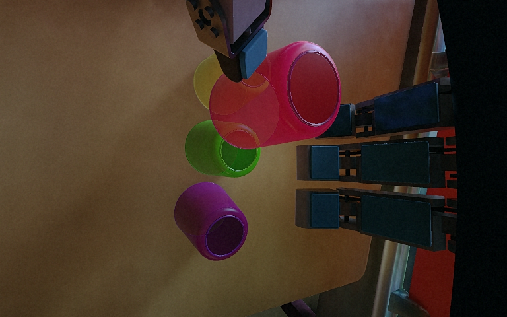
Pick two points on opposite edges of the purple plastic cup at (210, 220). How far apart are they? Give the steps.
Physical size ~ 6.0 cm
Opposite edges: (188, 239), (233, 202)
Size in the image = sqrt((233 - 188)**2 + (239 - 202)**2) = 58 px
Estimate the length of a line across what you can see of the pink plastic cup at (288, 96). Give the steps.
Physical size ~ 10.0 cm
Opposite edges: (215, 128), (338, 75)
Size in the image = sqrt((338 - 215)**2 + (128 - 75)**2) = 134 px
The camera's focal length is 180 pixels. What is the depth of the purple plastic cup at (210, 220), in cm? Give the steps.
Depth = focal length * physical size / size in the image = 180 * 6.0 / 58 = 18.6 cm
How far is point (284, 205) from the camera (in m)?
0.336
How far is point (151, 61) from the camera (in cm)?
21.5
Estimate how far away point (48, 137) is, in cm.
17.9
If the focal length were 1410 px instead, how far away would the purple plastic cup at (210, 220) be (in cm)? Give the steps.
Depth = focal length * physical size / size in the image = 1410 * 6.0 / 58 = 145.9 cm
